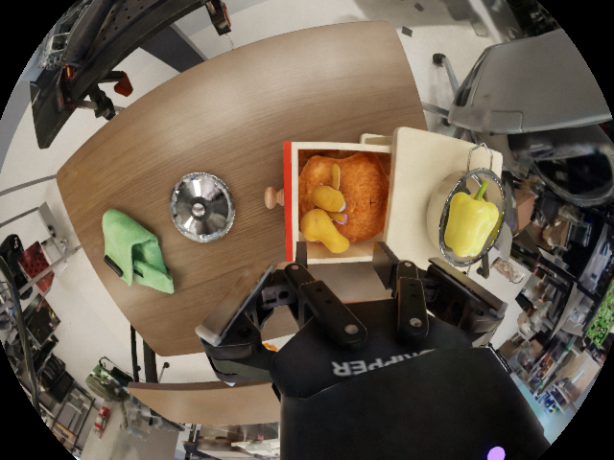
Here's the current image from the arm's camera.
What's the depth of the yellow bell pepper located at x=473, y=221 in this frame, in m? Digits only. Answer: 0.157
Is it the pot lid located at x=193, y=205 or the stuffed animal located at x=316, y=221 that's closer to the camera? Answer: stuffed animal
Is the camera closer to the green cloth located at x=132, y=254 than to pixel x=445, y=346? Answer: nope
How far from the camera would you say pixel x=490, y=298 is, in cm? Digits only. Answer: 8.1
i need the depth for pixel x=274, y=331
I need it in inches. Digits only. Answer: 14.5
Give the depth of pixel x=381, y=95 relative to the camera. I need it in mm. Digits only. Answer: 250
